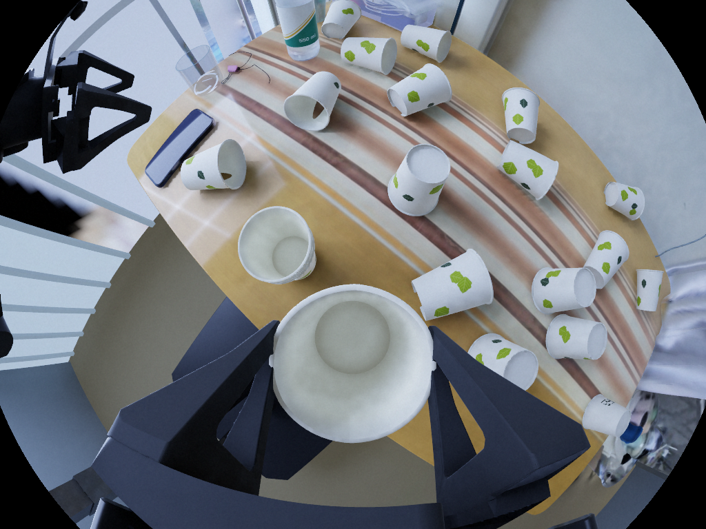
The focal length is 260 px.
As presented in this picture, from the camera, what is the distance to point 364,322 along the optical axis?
175mm

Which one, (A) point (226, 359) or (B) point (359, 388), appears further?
(B) point (359, 388)

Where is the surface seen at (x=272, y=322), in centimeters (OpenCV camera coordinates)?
(-3.3, 2.4, 10.2)

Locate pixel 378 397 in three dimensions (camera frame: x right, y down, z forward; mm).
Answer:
(14, 71, 128)

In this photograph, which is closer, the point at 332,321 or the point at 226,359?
the point at 226,359

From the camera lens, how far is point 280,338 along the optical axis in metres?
0.10

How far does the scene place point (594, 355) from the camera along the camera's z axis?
236mm

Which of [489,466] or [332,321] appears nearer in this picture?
[489,466]

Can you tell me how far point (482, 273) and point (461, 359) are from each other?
22.0cm

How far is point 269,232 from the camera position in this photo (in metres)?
0.28

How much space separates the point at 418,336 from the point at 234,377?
0.253ft

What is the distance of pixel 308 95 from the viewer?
29.7 cm

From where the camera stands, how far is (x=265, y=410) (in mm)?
85

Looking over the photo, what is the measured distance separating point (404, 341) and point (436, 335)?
48 mm

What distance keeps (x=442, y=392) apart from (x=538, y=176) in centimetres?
35.8

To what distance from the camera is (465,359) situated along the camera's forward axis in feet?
0.25

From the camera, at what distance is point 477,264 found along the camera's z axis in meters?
0.27
